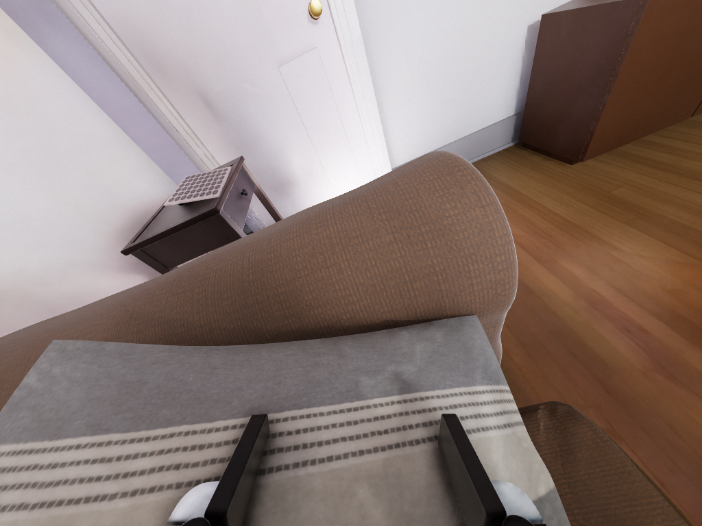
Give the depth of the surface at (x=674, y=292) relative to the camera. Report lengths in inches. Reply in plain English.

From the lens, the surface at (x=674, y=292) is about 26.4 inches away.

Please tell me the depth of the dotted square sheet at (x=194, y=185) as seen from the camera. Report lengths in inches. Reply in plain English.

Looking through the camera, the dotted square sheet at (x=194, y=185) is about 37.0 inches away.

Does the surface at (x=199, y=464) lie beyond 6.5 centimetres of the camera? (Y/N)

Y.

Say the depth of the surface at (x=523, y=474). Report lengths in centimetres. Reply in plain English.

The surface at (x=523, y=474) appears at a camera distance of 11.5 centimetres.

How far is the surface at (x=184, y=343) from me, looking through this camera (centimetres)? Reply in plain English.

The z-distance from the camera to the surface at (x=184, y=343) is 22.2 centimetres.

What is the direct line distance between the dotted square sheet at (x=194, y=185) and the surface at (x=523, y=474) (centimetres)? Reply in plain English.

Taking depth into account, the dotted square sheet at (x=194, y=185) and the surface at (x=523, y=474) are 120.6 centimetres apart.

